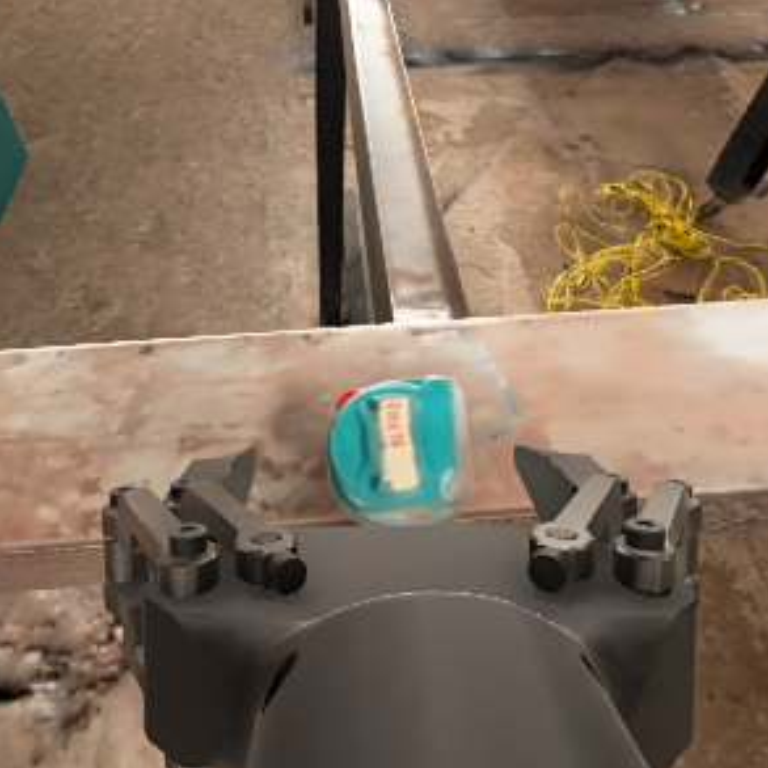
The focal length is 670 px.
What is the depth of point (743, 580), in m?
1.177
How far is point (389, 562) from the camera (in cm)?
12.1
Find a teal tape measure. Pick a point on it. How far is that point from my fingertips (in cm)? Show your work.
Where the fingertips would meet: at (385, 456), depth ≈ 22.8 cm
Teal tape measure: at (376, 465), depth ≈ 25.1 cm
Ahead = object depth − fingertip depth = 25.1 − 22.8 = 2.3 cm
Right of the fingertips ≈ -0.2 cm
Down from the fingertips ≈ 1.1 cm
Distance = √(ahead² + right² + down²) = √(2.3² + (-0.2)² + 1.1²) = 2.6 cm
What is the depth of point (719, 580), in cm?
117.8
